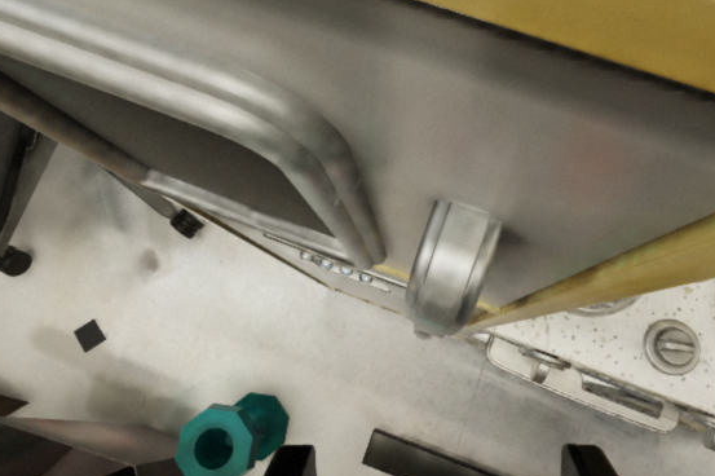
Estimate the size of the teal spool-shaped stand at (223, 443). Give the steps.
Real size ≈ 23.7 cm
Endpoints: (183, 474), (279, 400)
Apparent size = √((279 - 183)² + (474 - 400)²) = 121 px
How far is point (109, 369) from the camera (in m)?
1.006
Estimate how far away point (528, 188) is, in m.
0.091
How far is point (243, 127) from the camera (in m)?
0.091
